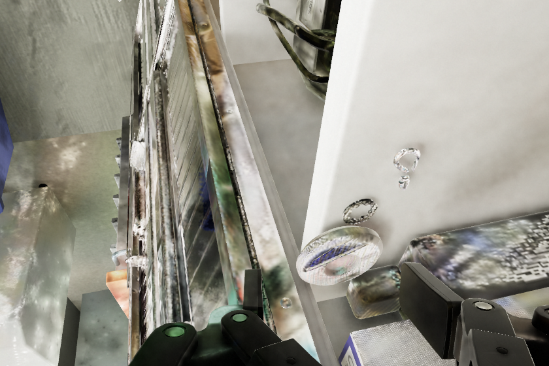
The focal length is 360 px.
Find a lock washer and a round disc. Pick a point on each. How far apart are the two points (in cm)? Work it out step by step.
Lock washer: at (346, 216), depth ≈ 16.5 cm
Round disc: at (343, 263), depth ≈ 18.4 cm
Gap across the image ≈ 2.5 cm
Depth gap = 18.4 - 16.5 = 1.9 cm
Straight-line distance = sqrt(gap across the image^2 + depth gap^2) = sqrt(2.5^2 + 1.9^2) = 3.1 cm
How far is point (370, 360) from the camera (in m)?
0.155
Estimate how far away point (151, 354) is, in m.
0.093
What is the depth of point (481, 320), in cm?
10.4
